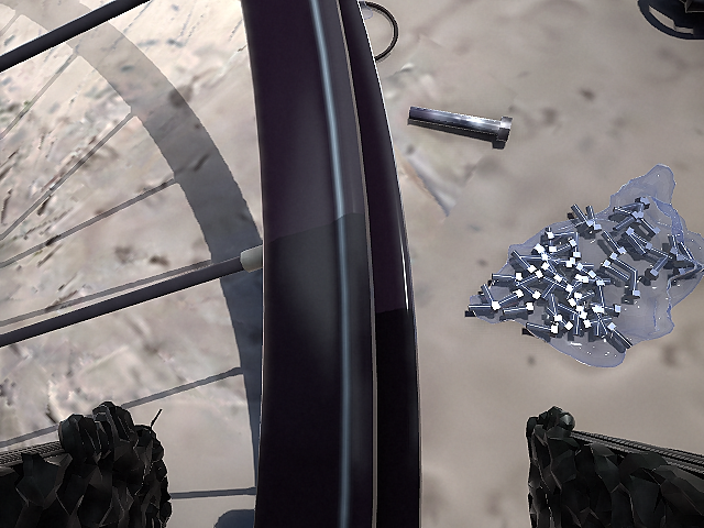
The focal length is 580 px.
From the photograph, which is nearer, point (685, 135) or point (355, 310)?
point (355, 310)

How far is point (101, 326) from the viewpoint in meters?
0.244

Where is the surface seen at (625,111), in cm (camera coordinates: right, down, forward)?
(12.6, -7.0, 26.8)

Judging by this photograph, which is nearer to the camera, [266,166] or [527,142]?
[266,166]

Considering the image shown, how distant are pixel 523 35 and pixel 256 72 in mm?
248

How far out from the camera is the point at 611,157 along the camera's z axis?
10.25 inches

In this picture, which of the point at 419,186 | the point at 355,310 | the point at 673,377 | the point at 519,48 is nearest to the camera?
the point at 355,310

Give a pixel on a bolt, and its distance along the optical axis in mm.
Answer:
(502,125), 256 mm

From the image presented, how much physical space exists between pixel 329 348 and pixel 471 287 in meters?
0.190

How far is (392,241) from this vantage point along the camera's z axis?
0.277 ft

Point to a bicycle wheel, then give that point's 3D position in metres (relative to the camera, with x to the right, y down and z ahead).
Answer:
(322, 340), at (-0.003, 0.008, 0.061)

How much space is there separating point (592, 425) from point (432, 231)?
9.9 centimetres

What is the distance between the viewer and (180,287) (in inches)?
3.35

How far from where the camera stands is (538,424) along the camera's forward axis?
6.5 cm

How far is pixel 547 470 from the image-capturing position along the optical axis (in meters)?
0.062

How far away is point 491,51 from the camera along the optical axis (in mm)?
283

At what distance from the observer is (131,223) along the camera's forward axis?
0.850 feet

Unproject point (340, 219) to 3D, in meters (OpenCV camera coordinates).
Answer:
(-0.001, -0.005, 0.063)
